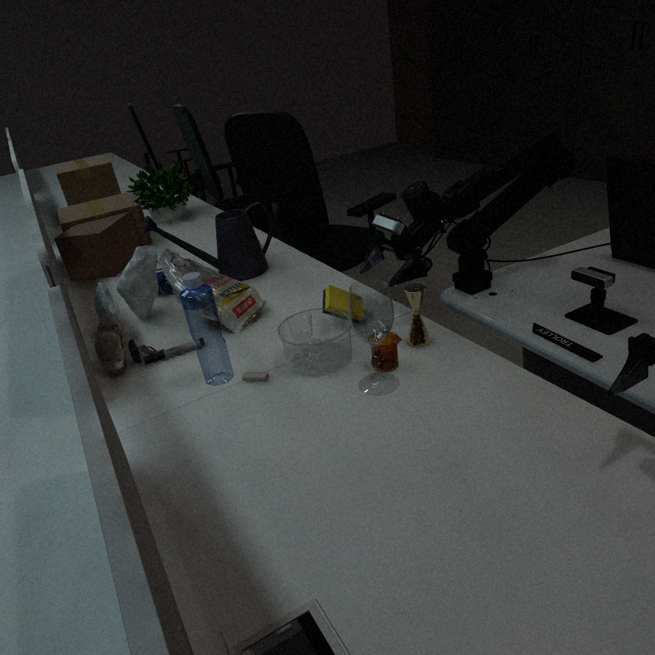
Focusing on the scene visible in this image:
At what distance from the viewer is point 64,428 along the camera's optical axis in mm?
1015

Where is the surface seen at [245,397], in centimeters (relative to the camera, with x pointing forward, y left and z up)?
(102.6, 15.8, -13.5)

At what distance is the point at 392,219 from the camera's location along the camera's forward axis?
1.098 metres

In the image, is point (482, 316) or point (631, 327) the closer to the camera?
point (631, 327)

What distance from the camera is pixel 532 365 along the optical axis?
1.297 m

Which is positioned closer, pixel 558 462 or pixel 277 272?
pixel 558 462

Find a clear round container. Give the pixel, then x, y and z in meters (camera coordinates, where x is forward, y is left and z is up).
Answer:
(321, 349), at (1.029, 0.012, -0.042)

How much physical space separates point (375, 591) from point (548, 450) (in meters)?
0.344

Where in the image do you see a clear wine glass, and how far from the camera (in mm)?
(362,306), 889 mm

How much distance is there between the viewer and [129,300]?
1.354 m

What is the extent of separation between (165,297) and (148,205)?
886 millimetres

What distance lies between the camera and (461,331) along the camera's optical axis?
2.600 m

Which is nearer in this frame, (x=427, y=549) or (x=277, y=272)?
(x=427, y=549)

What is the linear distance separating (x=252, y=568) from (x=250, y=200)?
1.949 metres

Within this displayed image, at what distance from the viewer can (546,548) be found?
0.650 metres

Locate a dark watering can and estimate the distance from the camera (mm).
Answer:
(236, 260), 1535 mm

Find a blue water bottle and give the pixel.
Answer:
(208, 345)

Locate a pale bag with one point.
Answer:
(135,293)

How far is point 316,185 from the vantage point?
2094 mm

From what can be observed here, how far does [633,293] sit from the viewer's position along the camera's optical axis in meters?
1.174

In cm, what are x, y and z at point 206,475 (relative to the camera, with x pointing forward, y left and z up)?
(84.5, 19.2, -23.7)

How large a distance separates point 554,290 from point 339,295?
0.497 meters
